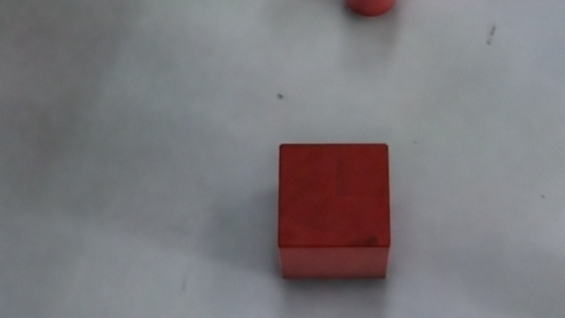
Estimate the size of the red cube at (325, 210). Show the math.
True size ≈ 4.9 cm
Endpoints: (278, 211), (389, 210)
Size in the image = √((389 - 278)² + (211 - 210)²) = 111 px
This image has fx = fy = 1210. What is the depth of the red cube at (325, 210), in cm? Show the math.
Depth = focal length × true size / size in the image = 1210 × 4.9 / 111 = 53.4 cm
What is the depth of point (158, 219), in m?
0.582
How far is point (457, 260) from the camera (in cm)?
57.6
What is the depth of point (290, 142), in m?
0.599
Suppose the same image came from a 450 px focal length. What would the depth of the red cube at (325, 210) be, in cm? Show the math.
Depth = focal length × true size / size in the image = 450 × 4.9 / 111 = 19.9 cm
